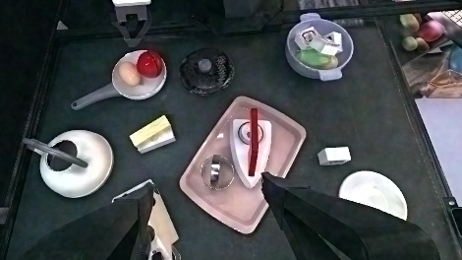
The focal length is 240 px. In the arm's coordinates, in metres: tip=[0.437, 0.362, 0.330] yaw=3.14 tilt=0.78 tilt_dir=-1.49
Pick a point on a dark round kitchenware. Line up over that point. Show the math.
Dark round kitchenware: pixel (205, 62)
Going straight down, the gripper lands at: (218, 208)
Offset right in the picture ≈ -0.003 m
Offset up in the picture ≈ 0.278 m
Picture right, in the arm's axes = (cos(yaw), sin(yaw)) = (cos(3.14), sin(3.14)) = (-1.000, 0.002)
Picture up, in the arm's axes = (-sin(yaw), cos(yaw)) = (-0.002, -1.000)
Move = offset right × picture right + offset up × picture up = -0.003 × (-1.000, 0.002) + 0.278 × (-0.002, -1.000) = (0.002, -0.278) m
Goal = tip + move = (0.437, 0.362) + (0.002, -0.278) = (0.439, 0.084) m
Length of the move = √(0.002² + (-0.278)²) = 0.278 m
Lined up before the move (within 0.02 m)? 0.278 ≥ 0.02, so no
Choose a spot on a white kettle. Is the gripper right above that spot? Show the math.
White kettle: pixel (85, 162)
Going straight down, the gripper lands at: (218, 208)
Offset right in the picture ≈ -0.203 m
Offset up in the picture ≈ 0.075 m
Picture right, in the arm's axes = (cos(yaw), sin(yaw)) = (cos(3.14), sin(3.14)) = (-1.000, 0.002)
Picture up, in the arm's axes = (-sin(yaw), cos(yaw)) = (-0.002, -1.000)
Move = offset right × picture right + offset up × picture up = -0.203 × (-1.000, 0.002) + 0.075 × (-0.002, -1.000) = (0.203, -0.075) m
Goal = tip + move = (0.437, 0.362) + (0.203, -0.075) = (0.640, 0.287) m
Length of the move = √(0.203² + (-0.075)²) = 0.216 m
Lined up (within 0.02 m)? 0.216 ≥ 0.02, so no
